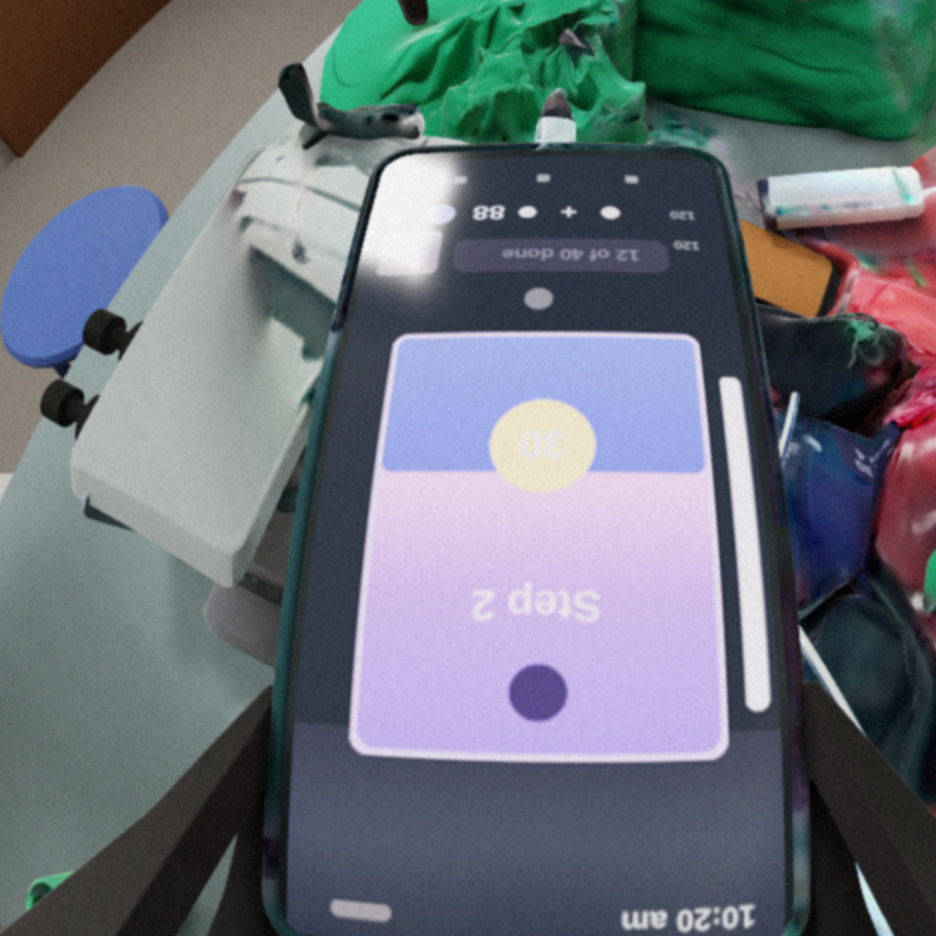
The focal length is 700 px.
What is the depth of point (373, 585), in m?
0.104
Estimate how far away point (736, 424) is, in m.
0.115
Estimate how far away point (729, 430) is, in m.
0.114
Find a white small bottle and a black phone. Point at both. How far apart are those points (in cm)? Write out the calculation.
White small bottle: at (872, 184), depth: about 38.7 cm
Black phone: at (579, 447), depth: about 11.3 cm
Difference in the image plane: about 28.9 cm
Depth difference = 38.7 - 11.3 = 27.4 cm
Straight-line distance = sqrt(difference in the image plane^2 + depth difference^2) = sqrt(28.9^2 + 27.4^2) = 39.8 cm
